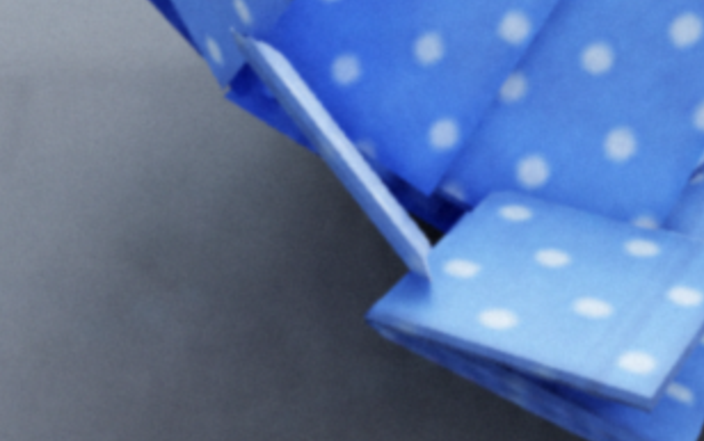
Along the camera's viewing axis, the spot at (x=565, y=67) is 48.6 centimetres out.
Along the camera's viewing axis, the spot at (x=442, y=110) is 49.4 centimetres out.
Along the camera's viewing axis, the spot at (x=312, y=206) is 52.9 centimetres out.
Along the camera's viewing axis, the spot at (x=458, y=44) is 49.4 centimetres out.
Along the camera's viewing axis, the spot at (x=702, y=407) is 44.3 centimetres out.
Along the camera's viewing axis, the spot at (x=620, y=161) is 47.6 centimetres out.
